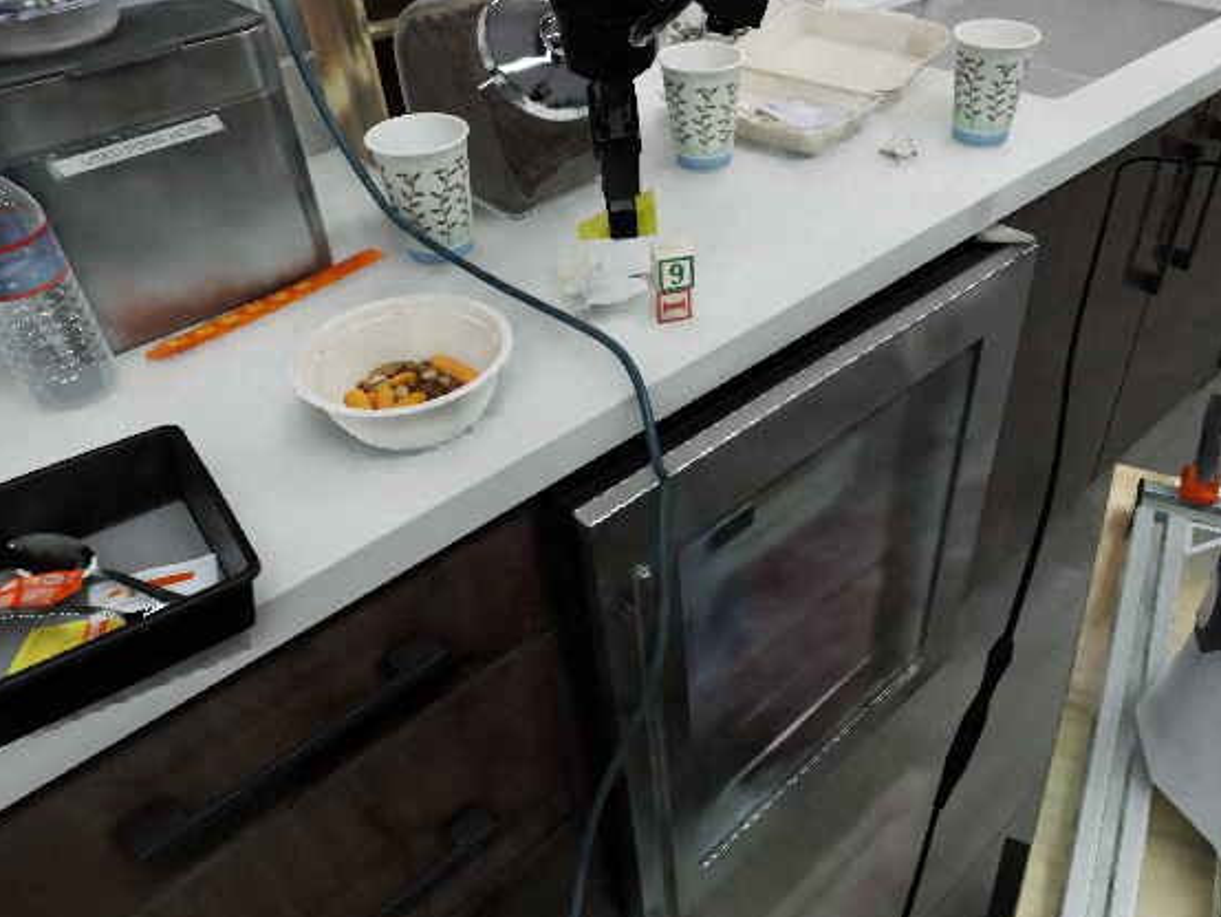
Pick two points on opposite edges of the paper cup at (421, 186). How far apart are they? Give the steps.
Real span ≈ 7.1 cm
Edge pixels: (386, 188), (469, 185)
Apparent span = √((469 − 386)² + (188 − 185)²) = 83 px
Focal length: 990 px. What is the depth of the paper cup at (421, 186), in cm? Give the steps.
Distance = focal length × real span ÷ apparent span = 990 × 7.1 ÷ 83 = 84.7 cm
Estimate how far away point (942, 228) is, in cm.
96.8
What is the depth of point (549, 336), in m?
0.817
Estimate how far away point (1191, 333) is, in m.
1.773
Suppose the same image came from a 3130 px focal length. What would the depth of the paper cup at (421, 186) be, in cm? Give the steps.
Distance = focal length × real span ÷ apparent span = 3130 × 7.1 ÷ 83 = 267.7 cm
